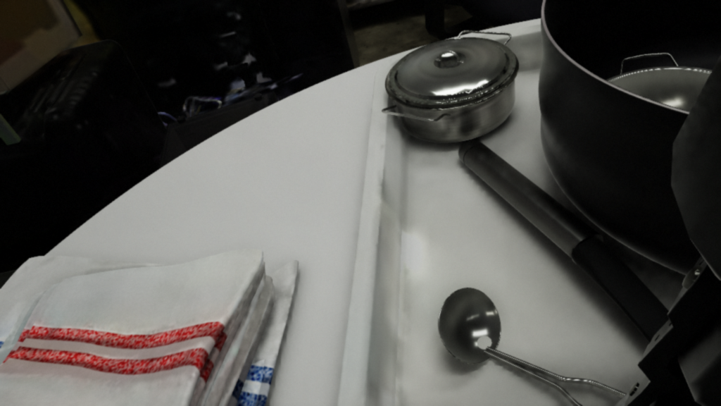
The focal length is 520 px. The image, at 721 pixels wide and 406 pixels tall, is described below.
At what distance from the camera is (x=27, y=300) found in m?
0.334

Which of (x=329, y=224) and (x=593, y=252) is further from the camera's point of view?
(x=329, y=224)

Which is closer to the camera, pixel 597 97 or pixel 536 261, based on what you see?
pixel 597 97

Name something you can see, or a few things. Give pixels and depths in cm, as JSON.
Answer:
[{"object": "metal cookware", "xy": [436, 82], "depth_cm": 36.4}, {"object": "ladle", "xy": [462, 323], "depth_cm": 26.2}]

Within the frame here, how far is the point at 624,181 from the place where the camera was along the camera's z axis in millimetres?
230

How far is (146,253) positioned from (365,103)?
0.706ft

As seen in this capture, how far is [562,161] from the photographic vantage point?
0.903ft

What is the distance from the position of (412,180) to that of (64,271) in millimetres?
240

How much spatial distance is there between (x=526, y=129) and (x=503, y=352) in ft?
0.588

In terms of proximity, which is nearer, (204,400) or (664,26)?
(204,400)

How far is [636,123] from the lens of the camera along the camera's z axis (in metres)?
0.208

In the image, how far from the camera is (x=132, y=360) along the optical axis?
259 mm

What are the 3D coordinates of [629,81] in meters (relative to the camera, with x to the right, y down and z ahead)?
(0.165, -0.075, 0.322)

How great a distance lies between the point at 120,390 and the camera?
244 millimetres

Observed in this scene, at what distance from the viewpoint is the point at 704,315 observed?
0.386ft

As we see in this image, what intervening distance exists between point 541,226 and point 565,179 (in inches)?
1.10

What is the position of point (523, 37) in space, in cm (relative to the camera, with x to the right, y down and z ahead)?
(13.0, -13.2, 41.6)

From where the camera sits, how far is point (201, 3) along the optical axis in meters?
1.364
